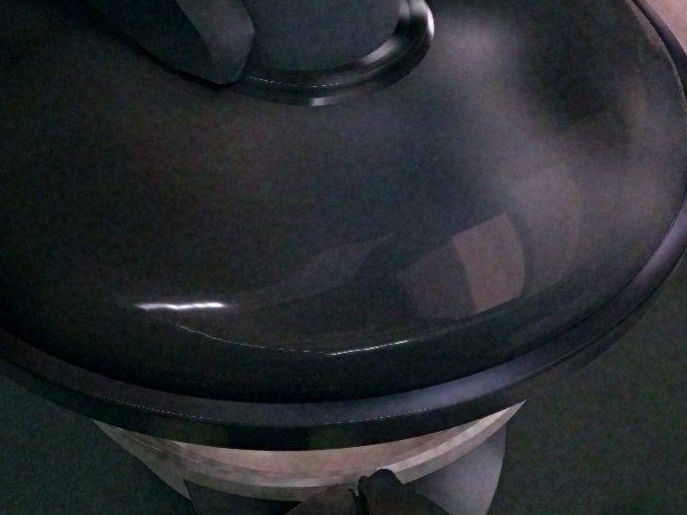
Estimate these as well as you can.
Query: Find the real distance, not the image one, between point [287, 178] and point [252, 464]. A rough figure will do.
Result: approximately 12 centimeters
Query: From the camera's viewpoint, is point [635, 306] closer in than point [593, 17]? Write 1 for yes and 0 for no.
Result: 1
Query: Camera-to-point [287, 178] range? A rough figure will do.
Result: approximately 10 centimeters
Query: Report the depth value at point [11, 193]. A rough figure will do.
Result: approximately 10 centimeters
Query: Point [511, 472] is less than 35 centimeters from camera, true? Write 1 for yes and 0 for no.
Result: 1
